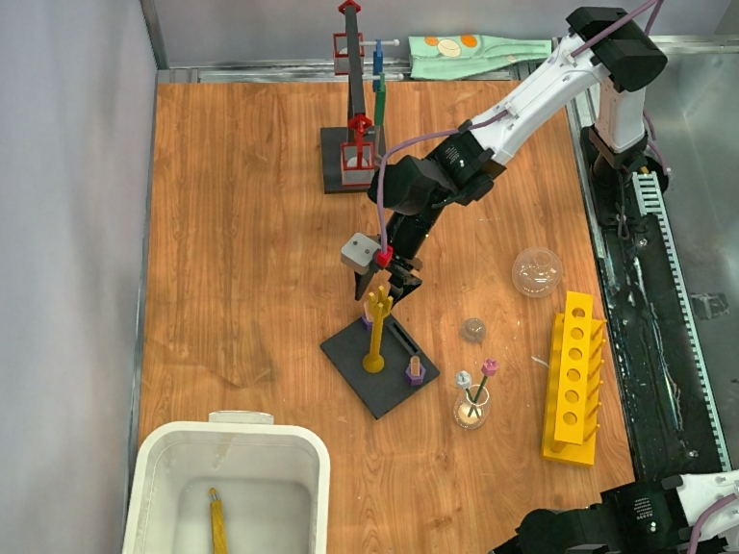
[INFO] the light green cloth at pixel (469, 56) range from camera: 1.6 metres.
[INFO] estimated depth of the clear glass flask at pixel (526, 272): 1.3 metres.
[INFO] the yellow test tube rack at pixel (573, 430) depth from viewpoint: 1.2 metres.
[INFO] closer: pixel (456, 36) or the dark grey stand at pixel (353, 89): The dark grey stand at pixel (353, 89).
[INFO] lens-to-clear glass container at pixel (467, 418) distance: 1.2 metres.
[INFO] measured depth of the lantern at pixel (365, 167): 1.3 metres.
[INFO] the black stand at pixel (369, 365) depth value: 1.3 metres.
